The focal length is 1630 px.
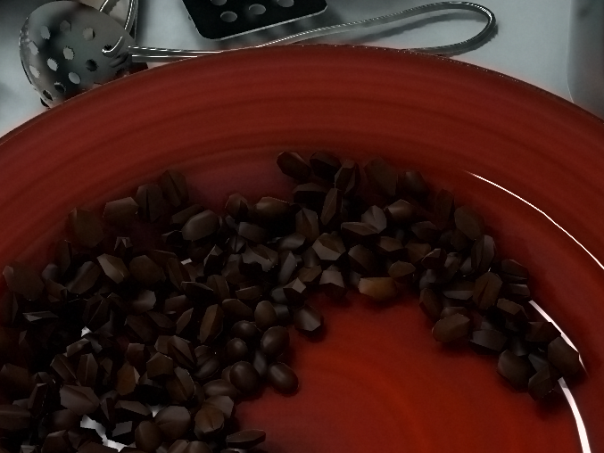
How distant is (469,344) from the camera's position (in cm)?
44.1

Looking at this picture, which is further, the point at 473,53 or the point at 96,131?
the point at 473,53

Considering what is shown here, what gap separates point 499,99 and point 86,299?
130 mm

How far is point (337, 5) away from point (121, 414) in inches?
6.45

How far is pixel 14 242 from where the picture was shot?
45.4 cm

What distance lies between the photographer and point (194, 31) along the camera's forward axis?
525mm

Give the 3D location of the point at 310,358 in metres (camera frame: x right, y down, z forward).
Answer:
(0.002, 0.036, 0.443)

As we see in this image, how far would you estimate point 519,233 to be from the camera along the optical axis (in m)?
0.453

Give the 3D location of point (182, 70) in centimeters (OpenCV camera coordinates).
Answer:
(-3.5, -4.6, 48.0)

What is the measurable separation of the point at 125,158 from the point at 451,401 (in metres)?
0.118

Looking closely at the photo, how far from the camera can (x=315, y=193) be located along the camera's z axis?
46.4cm

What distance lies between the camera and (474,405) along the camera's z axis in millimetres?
432

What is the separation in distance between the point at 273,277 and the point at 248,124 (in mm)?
48

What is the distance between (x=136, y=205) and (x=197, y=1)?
91 millimetres

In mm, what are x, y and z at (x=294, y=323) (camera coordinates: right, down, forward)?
(-2, 27, 449)

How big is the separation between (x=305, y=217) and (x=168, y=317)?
49 mm

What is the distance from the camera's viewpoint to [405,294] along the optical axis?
45.5 centimetres

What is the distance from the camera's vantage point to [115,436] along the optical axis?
0.428 metres

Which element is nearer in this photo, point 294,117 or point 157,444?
point 157,444

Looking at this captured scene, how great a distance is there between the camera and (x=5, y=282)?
44.9 centimetres

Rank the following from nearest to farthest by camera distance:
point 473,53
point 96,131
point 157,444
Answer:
point 157,444
point 96,131
point 473,53

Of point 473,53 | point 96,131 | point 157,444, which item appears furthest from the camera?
point 473,53
